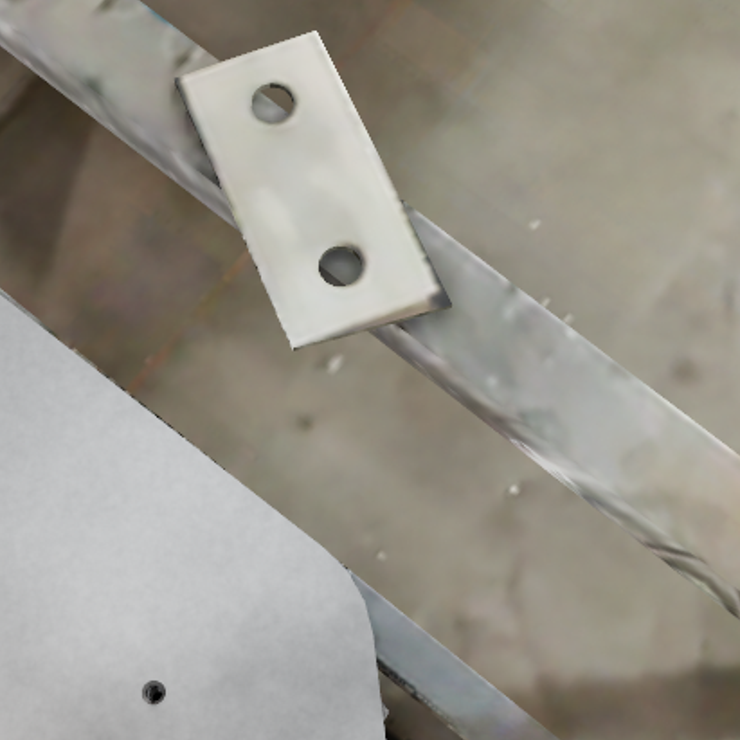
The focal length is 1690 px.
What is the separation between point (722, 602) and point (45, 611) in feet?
1.606

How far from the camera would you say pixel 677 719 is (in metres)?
1.303

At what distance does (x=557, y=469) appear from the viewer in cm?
52.5

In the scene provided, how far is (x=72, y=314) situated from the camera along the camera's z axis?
1.388 meters

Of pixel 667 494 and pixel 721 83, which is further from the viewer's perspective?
pixel 721 83

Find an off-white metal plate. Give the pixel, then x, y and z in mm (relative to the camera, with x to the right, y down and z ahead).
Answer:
(314, 152), at (-18, -69, 531)

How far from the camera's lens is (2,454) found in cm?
93.8

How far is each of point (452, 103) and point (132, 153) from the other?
27.7 cm

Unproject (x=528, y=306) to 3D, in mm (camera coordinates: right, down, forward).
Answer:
(49, -19, 521)

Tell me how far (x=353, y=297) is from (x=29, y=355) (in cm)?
47.6

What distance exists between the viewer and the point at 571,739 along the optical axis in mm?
1297

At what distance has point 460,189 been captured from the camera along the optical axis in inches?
56.21

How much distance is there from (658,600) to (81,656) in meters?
0.569

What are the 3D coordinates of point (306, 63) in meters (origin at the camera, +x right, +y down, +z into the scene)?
(-0.020, -0.098, 0.540)

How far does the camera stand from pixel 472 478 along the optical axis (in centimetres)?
135.5

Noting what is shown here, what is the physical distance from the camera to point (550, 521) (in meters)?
1.346

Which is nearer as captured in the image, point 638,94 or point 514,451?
point 514,451

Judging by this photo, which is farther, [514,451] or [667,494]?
[514,451]
